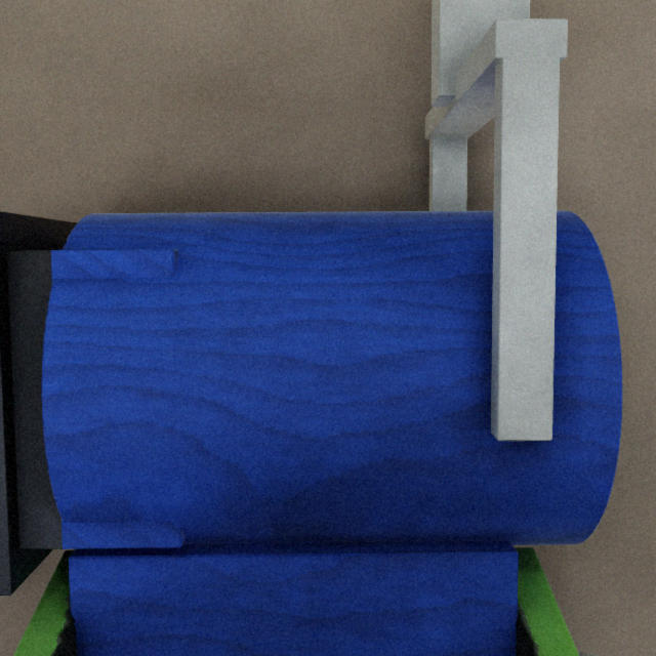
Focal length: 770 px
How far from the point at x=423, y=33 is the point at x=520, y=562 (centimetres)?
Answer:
12.1 cm
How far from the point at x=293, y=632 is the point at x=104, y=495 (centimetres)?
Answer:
3.9 cm
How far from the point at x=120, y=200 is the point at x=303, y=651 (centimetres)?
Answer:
11.3 cm
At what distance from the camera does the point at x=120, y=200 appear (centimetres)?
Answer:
18.6 cm
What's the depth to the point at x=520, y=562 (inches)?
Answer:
5.6 in
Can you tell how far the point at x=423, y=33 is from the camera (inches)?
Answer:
7.2 in
